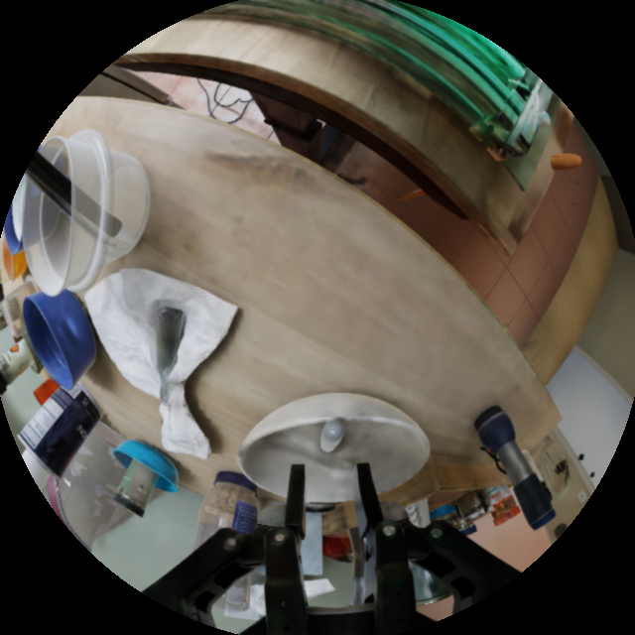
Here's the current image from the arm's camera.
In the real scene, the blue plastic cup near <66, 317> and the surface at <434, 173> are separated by 34.8 centimetres, point to point.
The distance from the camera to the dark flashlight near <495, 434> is 15.9 centimetres.
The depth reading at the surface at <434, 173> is 14.7 centimetres.
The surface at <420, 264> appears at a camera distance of 12.5 centimetres.
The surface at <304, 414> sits 11.4 centimetres from the camera.
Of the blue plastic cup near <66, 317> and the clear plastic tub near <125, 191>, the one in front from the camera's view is the clear plastic tub.
